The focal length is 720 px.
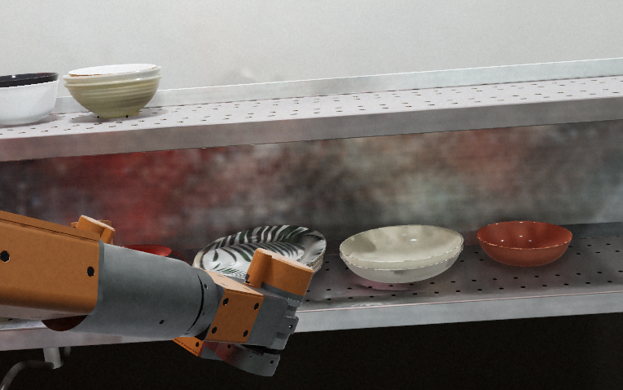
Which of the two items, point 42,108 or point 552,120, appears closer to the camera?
point 552,120

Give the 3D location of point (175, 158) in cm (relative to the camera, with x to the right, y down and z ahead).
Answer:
(-26.4, -7.0, 139.7)

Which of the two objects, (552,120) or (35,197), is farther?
(35,197)

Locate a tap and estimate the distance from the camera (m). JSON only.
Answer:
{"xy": [50, 352], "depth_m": 1.469}

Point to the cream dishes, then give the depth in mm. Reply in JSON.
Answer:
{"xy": [433, 269], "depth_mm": 1221}

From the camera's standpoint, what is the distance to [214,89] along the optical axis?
53.50 inches

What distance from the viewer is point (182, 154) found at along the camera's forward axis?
139.5 cm

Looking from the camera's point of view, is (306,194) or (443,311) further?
(306,194)

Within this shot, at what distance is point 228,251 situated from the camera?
4.393 feet

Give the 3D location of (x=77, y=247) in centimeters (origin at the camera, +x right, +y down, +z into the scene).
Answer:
(-15.5, 3.5, 47.6)

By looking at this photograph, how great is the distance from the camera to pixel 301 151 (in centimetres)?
139.3

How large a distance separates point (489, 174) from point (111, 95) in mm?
724

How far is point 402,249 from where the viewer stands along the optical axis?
137.7 cm

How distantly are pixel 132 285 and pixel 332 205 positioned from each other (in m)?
0.92

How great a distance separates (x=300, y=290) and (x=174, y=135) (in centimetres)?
48.8

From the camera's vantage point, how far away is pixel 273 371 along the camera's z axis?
705 mm

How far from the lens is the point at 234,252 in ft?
4.38

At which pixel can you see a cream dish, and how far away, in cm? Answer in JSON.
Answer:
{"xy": [370, 251], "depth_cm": 136.4}

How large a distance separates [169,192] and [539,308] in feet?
2.36

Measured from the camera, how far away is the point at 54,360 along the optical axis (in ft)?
4.84

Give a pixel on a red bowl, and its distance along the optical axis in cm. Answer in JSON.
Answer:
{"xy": [509, 237], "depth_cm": 139.4}
